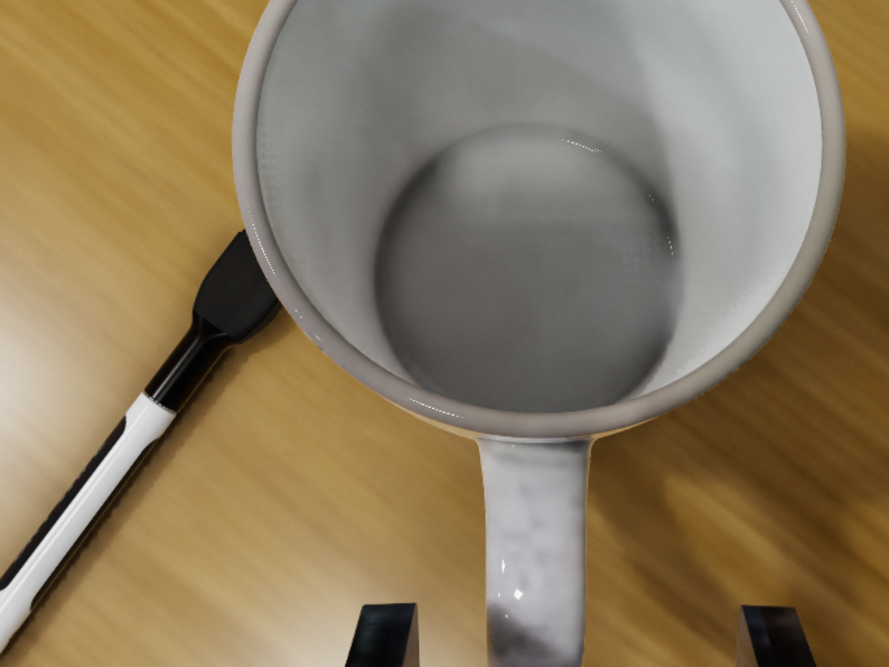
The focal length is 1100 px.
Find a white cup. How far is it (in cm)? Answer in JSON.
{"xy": [548, 242], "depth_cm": 27.3}
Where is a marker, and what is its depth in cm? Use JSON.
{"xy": [104, 482], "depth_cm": 25.8}
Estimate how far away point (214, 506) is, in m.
0.27
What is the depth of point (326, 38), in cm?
18.2
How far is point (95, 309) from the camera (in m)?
0.28
